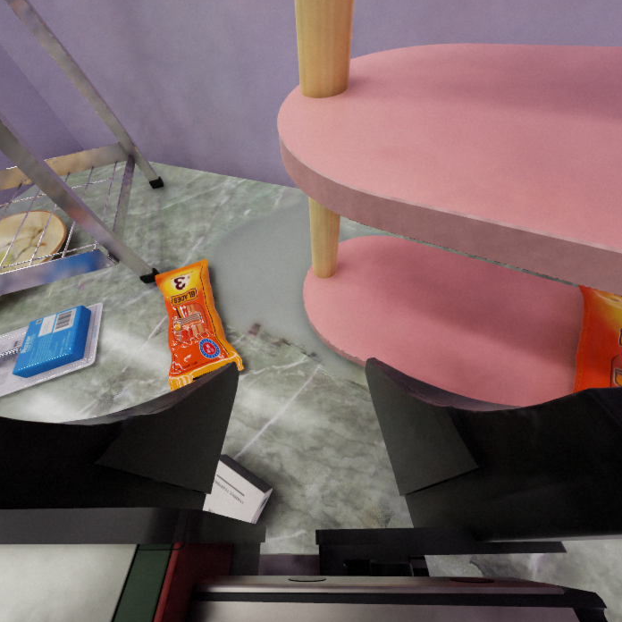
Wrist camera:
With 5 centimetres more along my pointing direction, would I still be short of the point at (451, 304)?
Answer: Yes.
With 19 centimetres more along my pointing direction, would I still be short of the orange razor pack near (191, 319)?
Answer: No.
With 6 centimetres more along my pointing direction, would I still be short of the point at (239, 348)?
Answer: Yes.
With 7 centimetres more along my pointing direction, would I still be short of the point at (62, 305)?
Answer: Yes.
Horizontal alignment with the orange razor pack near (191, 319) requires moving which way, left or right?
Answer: Left.
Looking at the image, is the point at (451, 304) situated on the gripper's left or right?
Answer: Right.
